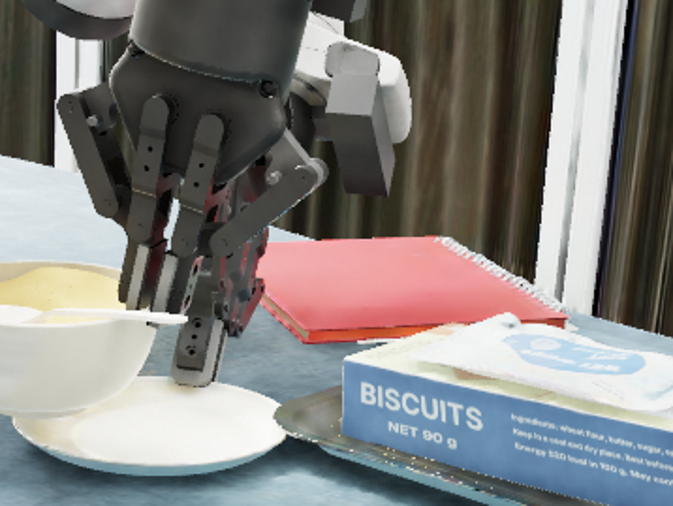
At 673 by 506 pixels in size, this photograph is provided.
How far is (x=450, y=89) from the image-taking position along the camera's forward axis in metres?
1.40

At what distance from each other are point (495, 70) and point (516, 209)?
10.3cm

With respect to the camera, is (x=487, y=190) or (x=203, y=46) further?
(x=487, y=190)

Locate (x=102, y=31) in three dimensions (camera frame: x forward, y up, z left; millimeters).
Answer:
(1113, 135, 142)

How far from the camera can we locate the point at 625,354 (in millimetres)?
898

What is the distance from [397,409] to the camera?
91.4 centimetres

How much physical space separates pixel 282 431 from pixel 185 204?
155 mm

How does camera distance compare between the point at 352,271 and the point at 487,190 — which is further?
the point at 487,190

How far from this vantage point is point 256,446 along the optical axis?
91.4 centimetres

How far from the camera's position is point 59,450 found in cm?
86.2

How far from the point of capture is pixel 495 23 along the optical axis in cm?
136.6

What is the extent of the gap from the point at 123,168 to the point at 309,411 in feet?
0.56

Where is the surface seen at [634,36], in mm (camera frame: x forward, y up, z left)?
(1293, 148, -204)

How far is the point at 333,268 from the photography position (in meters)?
1.24

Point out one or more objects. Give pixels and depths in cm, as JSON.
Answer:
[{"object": "off-white bowl", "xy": [79, 369], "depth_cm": 82.5}, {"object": "white spoon", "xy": [8, 316], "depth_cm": 87.6}]

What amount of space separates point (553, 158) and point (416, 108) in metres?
0.13

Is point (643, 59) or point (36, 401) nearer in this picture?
point (36, 401)

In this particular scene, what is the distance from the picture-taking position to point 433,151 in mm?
1412
